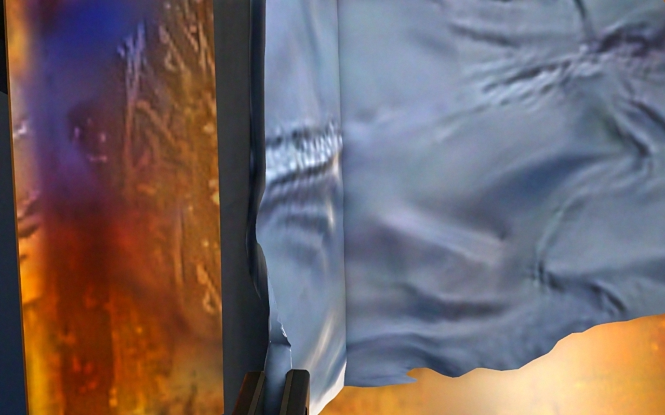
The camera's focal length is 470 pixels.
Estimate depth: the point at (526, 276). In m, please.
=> 0.398 meters.
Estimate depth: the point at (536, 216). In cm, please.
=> 40.2 centimeters.
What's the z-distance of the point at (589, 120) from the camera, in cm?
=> 40.9 centimeters.
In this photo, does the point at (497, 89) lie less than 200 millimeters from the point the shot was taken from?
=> No.
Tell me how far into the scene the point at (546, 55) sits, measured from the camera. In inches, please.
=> 16.2 inches.
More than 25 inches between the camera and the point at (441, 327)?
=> No.
